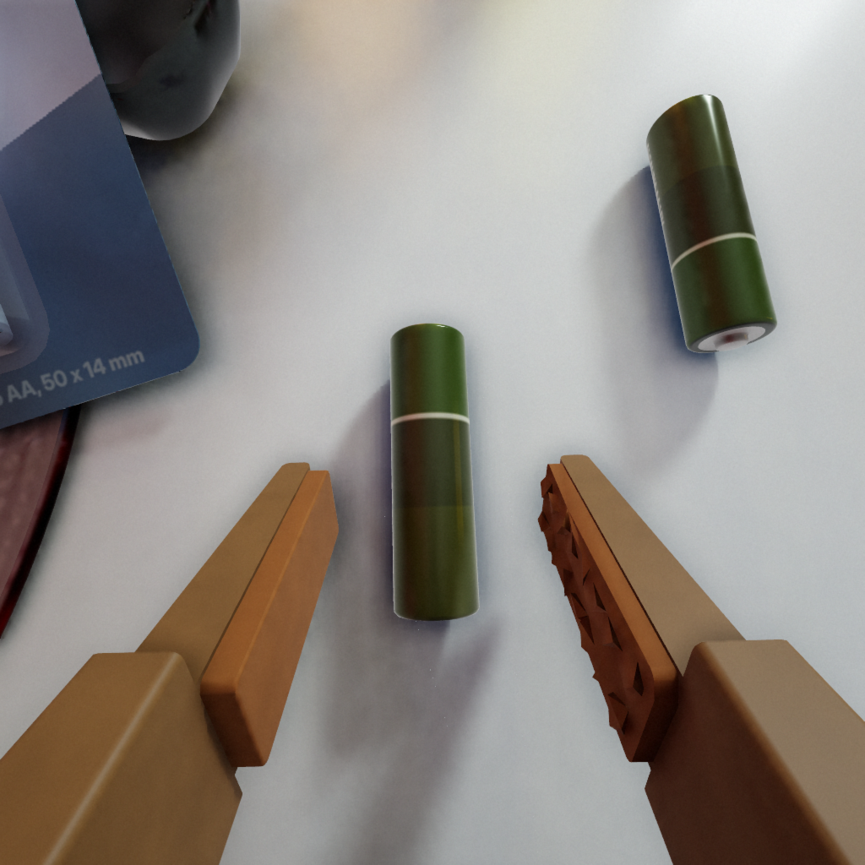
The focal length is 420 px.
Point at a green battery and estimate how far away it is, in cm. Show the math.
Position in the image: (417, 492)
Endpoints: (428, 323), (437, 620)
Span in the image = sqrt((437 - 428)^2 + (620 - 323)^2) = 297 px
Actual span ≈ 4.8 cm
Distance = focal length * actual span / span in the image = 420 * 4.8 / 297 = 6.8 cm
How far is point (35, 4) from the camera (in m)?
0.075
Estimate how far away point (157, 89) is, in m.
0.079
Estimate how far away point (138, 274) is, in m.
0.079
